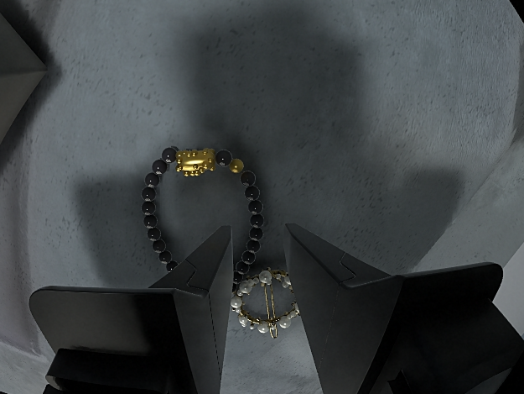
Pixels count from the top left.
the round white pearl hair clip at column 286, row 323 fingertip range - 6.1 centimeters
the spot at pixel column 450, row 112 gripper-relative location - 9.3 centimeters to the right, 5.5 centimeters up, 1.6 centimeters forward
the spot at pixel column 520, row 217/the spot at pixel column 1, row 239 closer to jaws - The spot at pixel column 1, row 239
